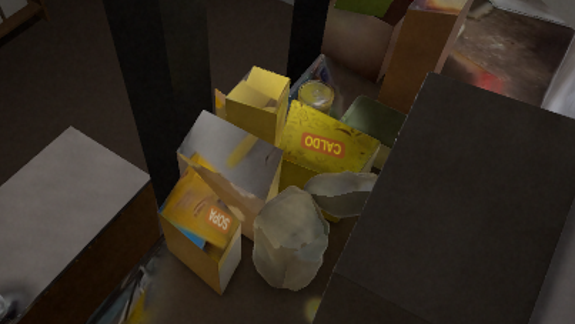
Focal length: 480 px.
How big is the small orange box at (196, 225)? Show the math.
Actual span ~ 16.6 cm
Endpoints: (168, 195), (235, 268)
Span in pixels = sqrt((235 - 168)**2 + (268 - 195)**2) = 99 px
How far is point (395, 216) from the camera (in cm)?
43.2
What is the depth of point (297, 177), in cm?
80.4
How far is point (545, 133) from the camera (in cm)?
48.2
